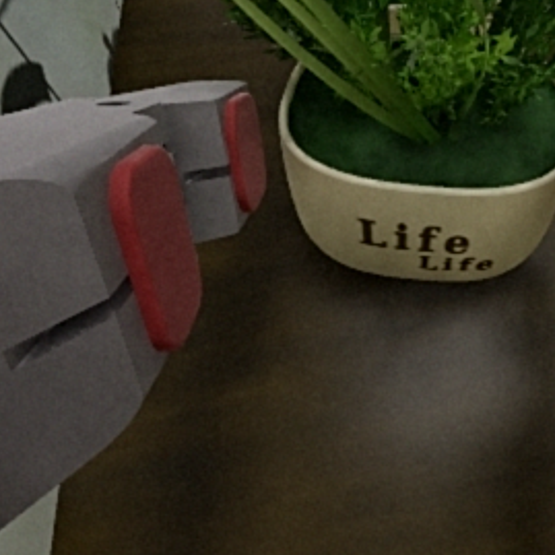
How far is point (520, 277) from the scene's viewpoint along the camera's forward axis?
0.563ft

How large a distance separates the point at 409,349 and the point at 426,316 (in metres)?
0.016

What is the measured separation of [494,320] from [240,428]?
0.108 meters

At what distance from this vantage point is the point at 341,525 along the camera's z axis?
159 millimetres

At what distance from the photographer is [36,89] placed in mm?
219

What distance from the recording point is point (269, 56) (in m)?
0.269

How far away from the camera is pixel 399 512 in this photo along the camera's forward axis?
0.155 meters

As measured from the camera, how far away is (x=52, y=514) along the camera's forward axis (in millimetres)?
195

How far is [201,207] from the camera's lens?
119 mm

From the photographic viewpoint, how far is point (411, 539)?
0.150 meters

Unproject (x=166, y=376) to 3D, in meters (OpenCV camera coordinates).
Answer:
(-0.034, 0.037, 0.201)

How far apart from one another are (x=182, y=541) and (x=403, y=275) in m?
0.118

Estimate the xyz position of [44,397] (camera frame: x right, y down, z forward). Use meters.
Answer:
(-0.023, 0.013, 0.063)
